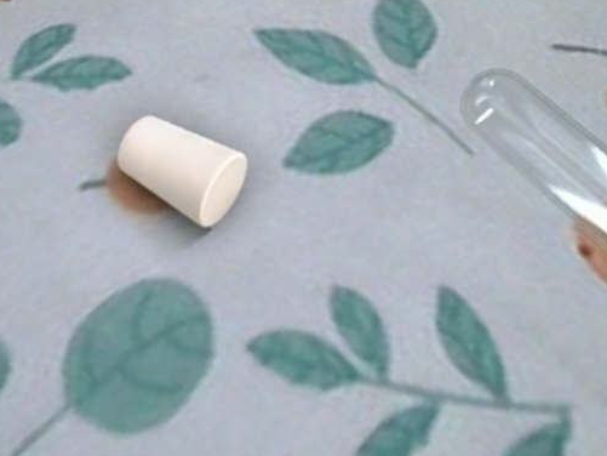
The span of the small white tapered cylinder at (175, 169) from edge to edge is 0.7 inches.
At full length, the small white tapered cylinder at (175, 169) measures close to 1.2 inches.
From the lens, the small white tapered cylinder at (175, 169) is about 5.5 inches away.
